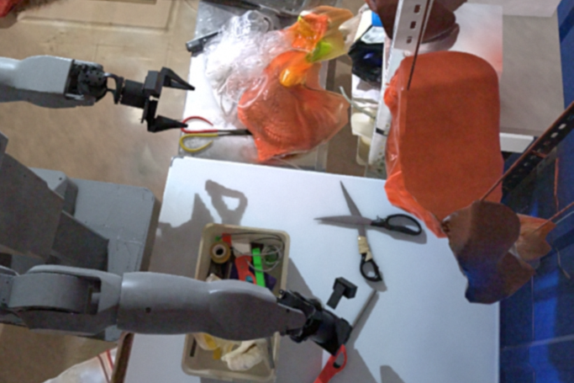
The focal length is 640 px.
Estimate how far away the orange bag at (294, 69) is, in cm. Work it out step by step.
Actual size ≈ 34.5 cm
Opposite edges: (291, 153), (297, 21)
Size in pixels = √((297 - 291)² + (153 - 21)²) = 132 px
Distance from the camera = focal length × actual size / size in pixels = 640 × 34.5 / 132 = 167.3 cm
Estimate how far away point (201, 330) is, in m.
1.119
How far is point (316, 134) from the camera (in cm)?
153.7
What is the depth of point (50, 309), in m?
1.065
